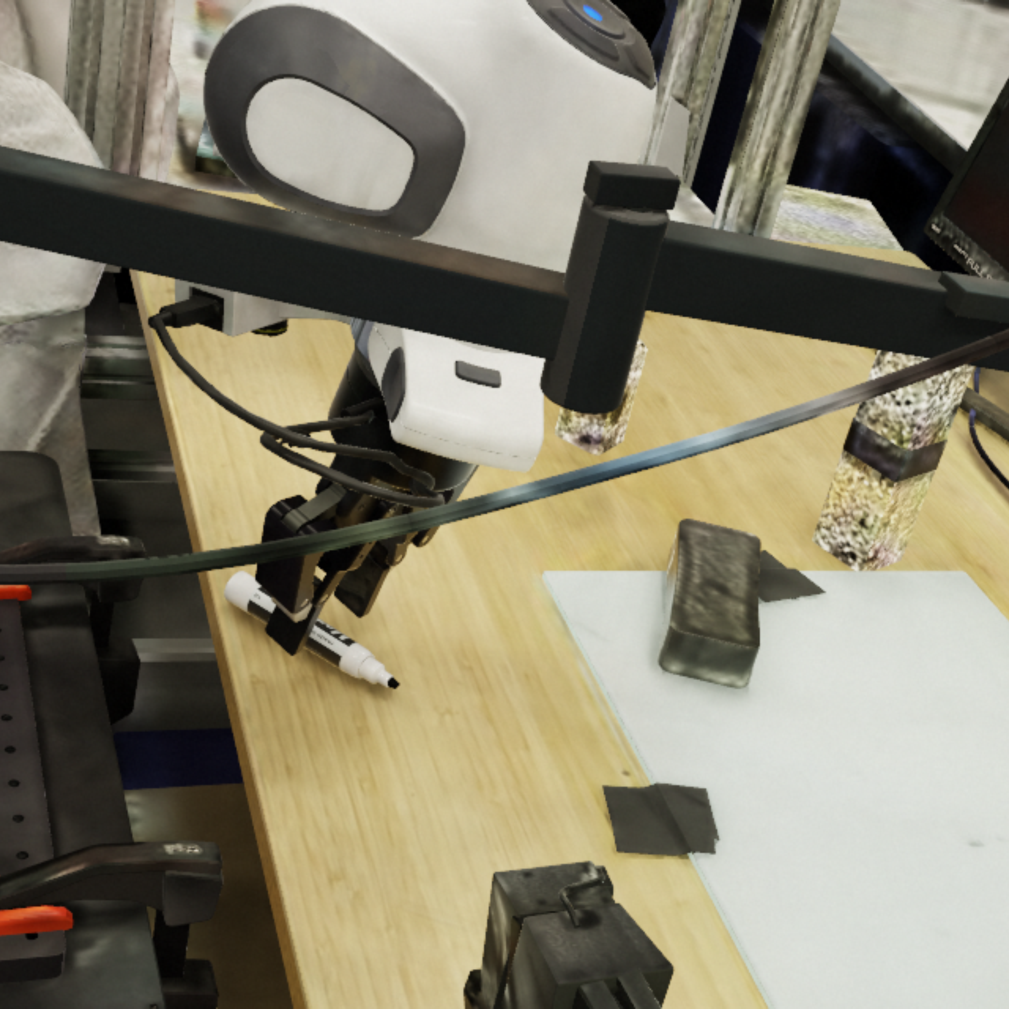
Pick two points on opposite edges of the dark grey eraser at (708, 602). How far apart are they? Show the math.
Actual size ≈ 5.5 cm
Edges: (665, 598), (758, 608)
Apparent size = √((758 - 665)² + (608 - 598)²) = 94 px
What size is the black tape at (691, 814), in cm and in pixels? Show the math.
Actual size ≈ 5.2 cm
Edges: (611, 821), (713, 817)
Apparent size = √((713 - 611)² + (821 - 817)²) = 102 px
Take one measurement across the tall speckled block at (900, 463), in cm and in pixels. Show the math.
Actual size ≈ 6.1 cm
Edges: (843, 443), (933, 475)
Apparent size = √((933 - 843)² + (475 - 443)²) = 96 px
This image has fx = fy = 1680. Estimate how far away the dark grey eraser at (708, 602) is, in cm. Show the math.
Distance = focal length · actual size / apparent size = 1680 · 5.5 / 94 = 98.3 cm
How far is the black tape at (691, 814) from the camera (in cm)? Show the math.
Distance = focal length · actual size / apparent size = 1680 · 5.2 / 102 = 85.6 cm
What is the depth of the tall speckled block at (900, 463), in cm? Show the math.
Distance = focal length · actual size / apparent size = 1680 · 6.1 / 96 = 106.8 cm
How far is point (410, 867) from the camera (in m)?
0.767
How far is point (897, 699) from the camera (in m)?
0.963
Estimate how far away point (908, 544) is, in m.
1.132
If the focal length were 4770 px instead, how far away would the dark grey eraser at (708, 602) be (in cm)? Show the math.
Distance = focal length · actual size / apparent size = 4770 · 5.5 / 94 = 279.1 cm
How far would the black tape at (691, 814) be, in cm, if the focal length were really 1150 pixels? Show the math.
Distance = focal length · actual size / apparent size = 1150 · 5.2 / 102 = 58.6 cm
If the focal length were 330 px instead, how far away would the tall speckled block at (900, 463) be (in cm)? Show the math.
Distance = focal length · actual size / apparent size = 330 · 6.1 / 96 = 21.0 cm
